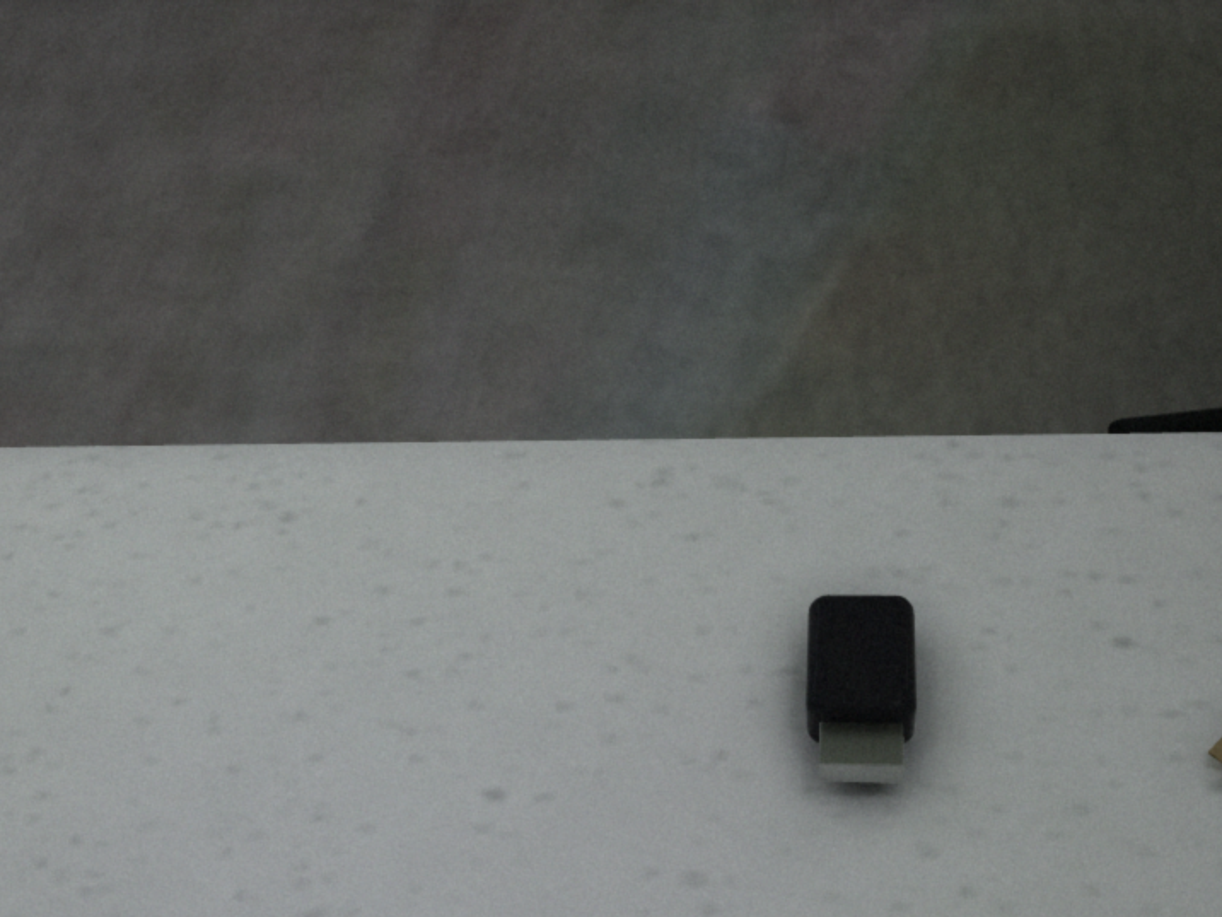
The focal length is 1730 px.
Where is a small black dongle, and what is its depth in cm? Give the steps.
Pixel: (874, 673)
Edges: (805, 689), (916, 689)
Apparent span = 916 - 805 = 111 px
True span ~ 1.6 cm
Distance from the camera = focal length * true span / apparent span = 1730 * 1.6 / 111 = 24.9 cm
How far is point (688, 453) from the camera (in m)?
0.310
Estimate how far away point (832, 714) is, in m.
0.254
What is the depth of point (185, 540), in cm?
31.7
